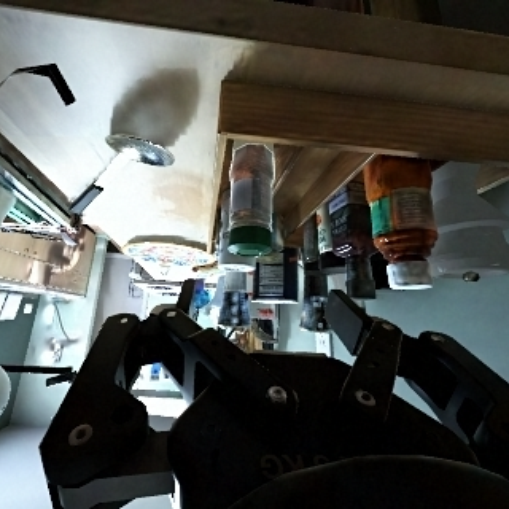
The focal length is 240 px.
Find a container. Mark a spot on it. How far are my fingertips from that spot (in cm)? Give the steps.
Where the fingertips would meet: at (259, 289), depth ≈ 17.0 cm
Container: at (248, 190), depth ≈ 21.9 cm
Forward = object depth - fingertip depth = 21.9 - 17.0 = 4.9 cm
Right of the fingertips ≈ -0.1 cm
Down from the fingertips ≈ -8.2 cm
Straight-line distance = √(forward² + right² + down²) = √(4.9² + (-0.1)² + (-8.2)²) = 9.6 cm
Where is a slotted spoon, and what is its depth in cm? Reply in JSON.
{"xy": [164, 161], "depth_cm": 27.1}
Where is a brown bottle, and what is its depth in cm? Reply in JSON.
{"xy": [411, 185], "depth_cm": 20.0}
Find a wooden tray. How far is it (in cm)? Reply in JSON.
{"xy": [310, 132], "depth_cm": 18.9}
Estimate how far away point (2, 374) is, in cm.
39.2
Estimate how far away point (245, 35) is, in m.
0.17
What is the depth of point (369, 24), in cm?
18.2
